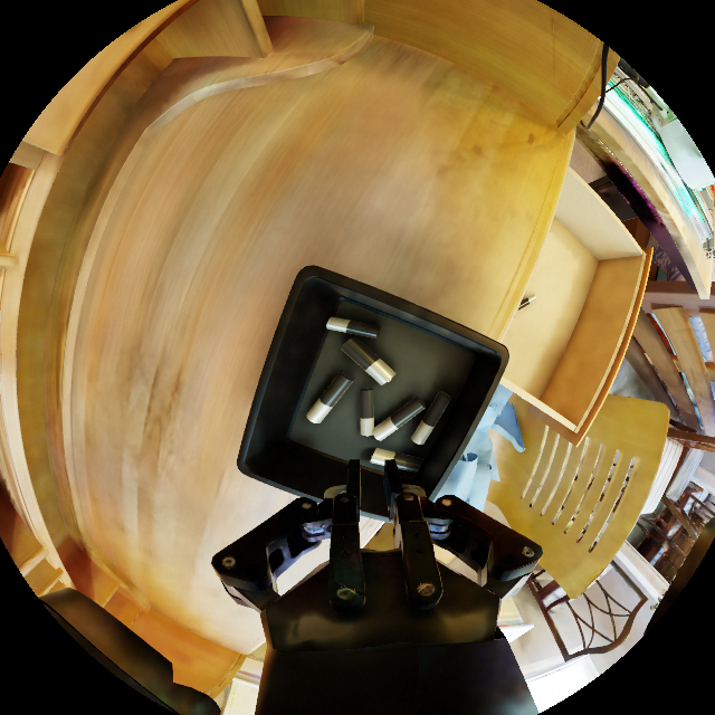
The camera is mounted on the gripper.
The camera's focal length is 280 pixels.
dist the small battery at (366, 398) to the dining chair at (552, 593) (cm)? 162.9
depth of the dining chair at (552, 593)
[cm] 77.5
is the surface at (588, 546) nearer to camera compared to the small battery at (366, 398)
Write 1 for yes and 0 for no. 0
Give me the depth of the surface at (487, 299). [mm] 226
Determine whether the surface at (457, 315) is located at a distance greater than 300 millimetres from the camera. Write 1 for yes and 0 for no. 0
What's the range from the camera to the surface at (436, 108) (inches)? 7.5
